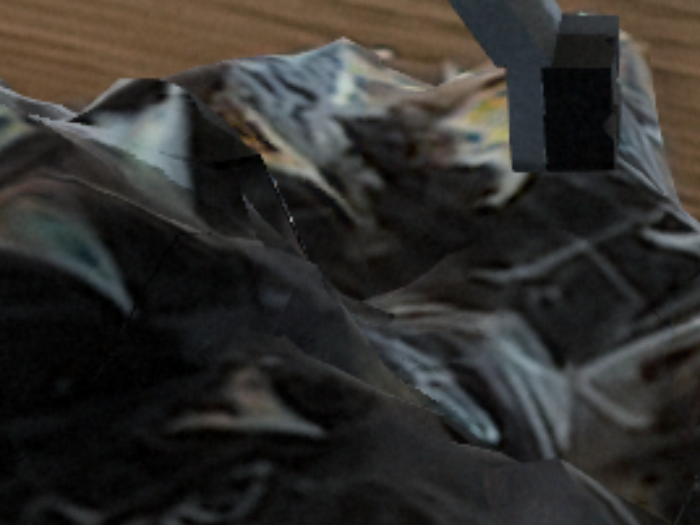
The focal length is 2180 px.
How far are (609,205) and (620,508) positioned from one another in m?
0.12

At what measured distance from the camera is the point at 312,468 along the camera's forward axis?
0.26 meters

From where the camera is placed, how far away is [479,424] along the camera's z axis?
1.064 feet

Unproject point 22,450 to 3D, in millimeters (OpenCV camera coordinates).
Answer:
(-39, 22, 258)

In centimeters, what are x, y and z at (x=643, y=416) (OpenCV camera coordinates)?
(4.5, 2.4, 33.6)

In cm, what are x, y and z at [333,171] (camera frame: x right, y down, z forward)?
(-0.3, -1.6, 38.4)

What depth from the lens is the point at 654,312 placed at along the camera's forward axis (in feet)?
1.14

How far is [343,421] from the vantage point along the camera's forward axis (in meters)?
0.26

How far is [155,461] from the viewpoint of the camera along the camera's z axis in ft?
0.84

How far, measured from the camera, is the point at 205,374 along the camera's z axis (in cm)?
26.6

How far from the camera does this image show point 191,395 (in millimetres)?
263

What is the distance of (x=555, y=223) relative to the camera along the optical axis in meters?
0.35

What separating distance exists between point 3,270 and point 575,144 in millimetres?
85

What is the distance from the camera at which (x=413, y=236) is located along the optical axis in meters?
0.37

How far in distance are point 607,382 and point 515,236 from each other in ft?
0.10
